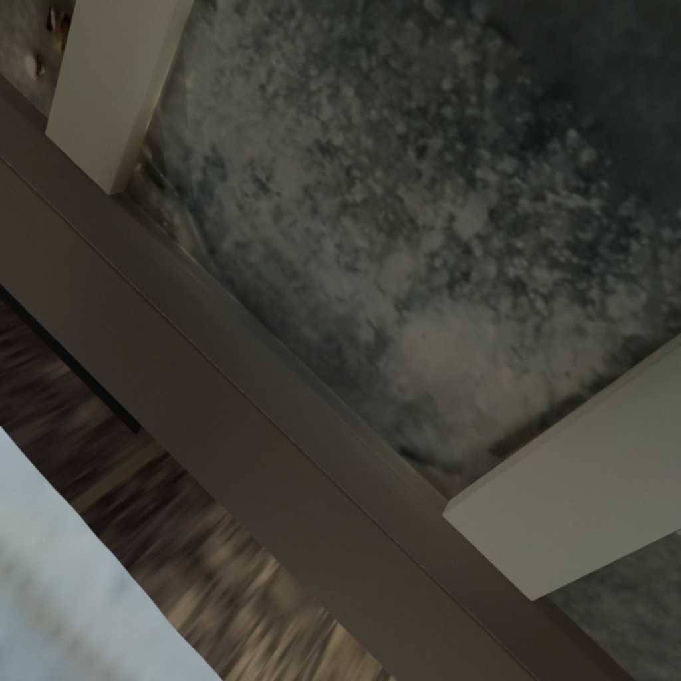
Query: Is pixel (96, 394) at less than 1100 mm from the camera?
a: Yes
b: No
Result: a
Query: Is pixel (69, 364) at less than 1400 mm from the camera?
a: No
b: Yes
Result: b
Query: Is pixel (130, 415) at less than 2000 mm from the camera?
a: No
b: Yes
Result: b
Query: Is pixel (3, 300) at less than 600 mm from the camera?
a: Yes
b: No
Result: b
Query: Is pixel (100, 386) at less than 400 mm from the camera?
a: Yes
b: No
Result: b
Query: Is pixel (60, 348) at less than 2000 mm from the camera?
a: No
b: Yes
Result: b
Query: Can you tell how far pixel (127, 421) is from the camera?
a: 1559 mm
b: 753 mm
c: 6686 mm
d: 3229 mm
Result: b
